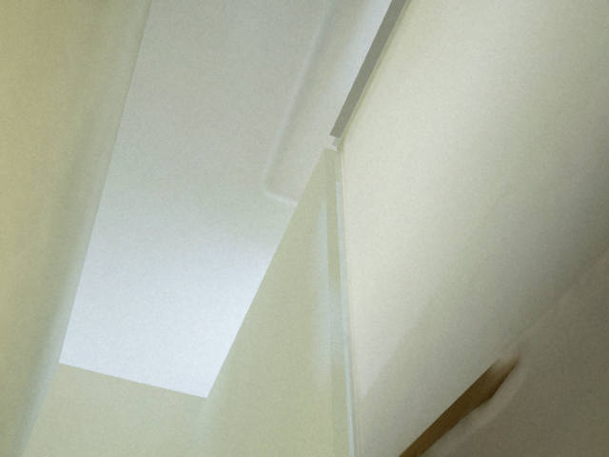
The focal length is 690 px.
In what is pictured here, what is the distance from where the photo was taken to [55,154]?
60.0 cm

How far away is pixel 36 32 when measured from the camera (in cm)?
40.0

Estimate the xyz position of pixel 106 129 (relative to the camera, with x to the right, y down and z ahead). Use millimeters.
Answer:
(-274, -137, 951)

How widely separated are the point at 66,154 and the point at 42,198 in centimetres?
7.3

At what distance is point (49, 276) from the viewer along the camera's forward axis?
0.840m

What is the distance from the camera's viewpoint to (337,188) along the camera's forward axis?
1.039 meters

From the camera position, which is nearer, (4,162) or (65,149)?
(4,162)

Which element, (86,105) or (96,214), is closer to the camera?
(86,105)

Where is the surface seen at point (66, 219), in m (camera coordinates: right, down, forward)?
(-0.284, -0.011, 0.821)

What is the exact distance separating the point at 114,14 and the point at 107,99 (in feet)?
0.592

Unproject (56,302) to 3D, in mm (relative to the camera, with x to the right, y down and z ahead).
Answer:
(-369, 110, 1025)

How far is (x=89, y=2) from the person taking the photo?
53.5 cm

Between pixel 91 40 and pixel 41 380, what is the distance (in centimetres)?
77.8

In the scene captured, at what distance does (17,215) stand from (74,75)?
0.131 m

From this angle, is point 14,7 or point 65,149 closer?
point 14,7

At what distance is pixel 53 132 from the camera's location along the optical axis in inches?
21.93

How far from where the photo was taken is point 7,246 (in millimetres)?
512

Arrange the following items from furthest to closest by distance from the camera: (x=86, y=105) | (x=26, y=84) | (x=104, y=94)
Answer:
(x=104, y=94) > (x=86, y=105) > (x=26, y=84)

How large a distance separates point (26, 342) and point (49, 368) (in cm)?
51.1

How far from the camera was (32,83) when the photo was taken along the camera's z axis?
430 millimetres

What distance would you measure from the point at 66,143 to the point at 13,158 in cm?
20.1

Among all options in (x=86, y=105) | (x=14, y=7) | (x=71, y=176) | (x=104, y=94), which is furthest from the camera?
(x=104, y=94)

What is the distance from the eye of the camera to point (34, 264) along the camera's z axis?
681mm
